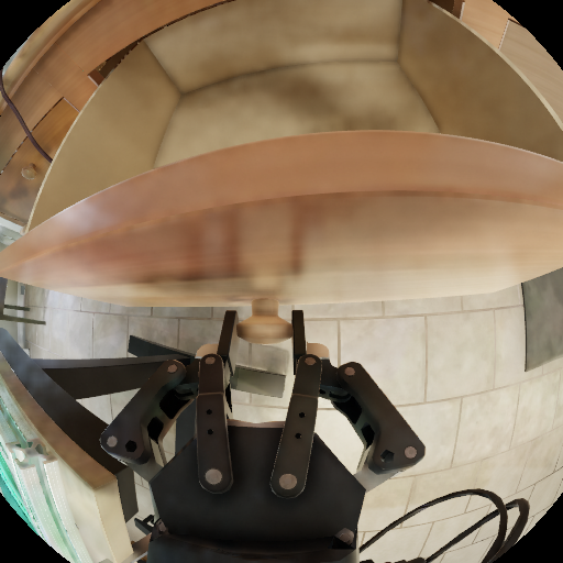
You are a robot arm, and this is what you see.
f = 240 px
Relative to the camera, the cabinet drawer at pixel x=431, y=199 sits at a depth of 4.1 centimetres.
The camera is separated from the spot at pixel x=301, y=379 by 10.1 centimetres.
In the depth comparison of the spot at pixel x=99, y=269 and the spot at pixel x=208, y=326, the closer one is the spot at pixel x=99, y=269.
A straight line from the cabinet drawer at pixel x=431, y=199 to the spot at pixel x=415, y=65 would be 34.2 centimetres long.
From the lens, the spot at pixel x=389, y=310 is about 75.7 centimetres away.
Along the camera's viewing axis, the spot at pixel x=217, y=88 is 29.2 centimetres out.
